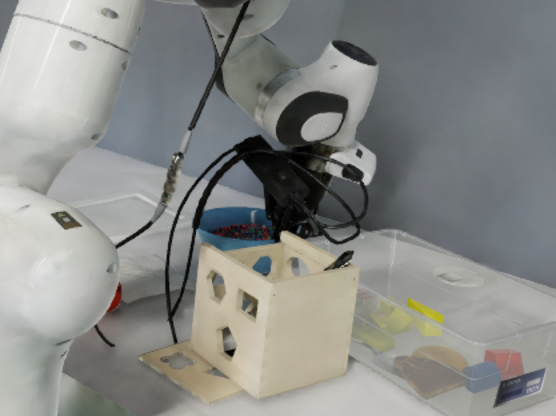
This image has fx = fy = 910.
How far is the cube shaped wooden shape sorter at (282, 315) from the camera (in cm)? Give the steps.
Physical size: about 19.5 cm
Edges: (194, 307), (353, 322)
Size in the image = sqrt((353 - 194)^2 + (322 - 307)^2) = 160 px
Distance = focal length * physical size / size in the image = 910 * 19.5 / 160 = 110.9 cm
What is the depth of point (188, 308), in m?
1.296
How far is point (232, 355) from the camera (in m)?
1.120
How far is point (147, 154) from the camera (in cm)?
207.0
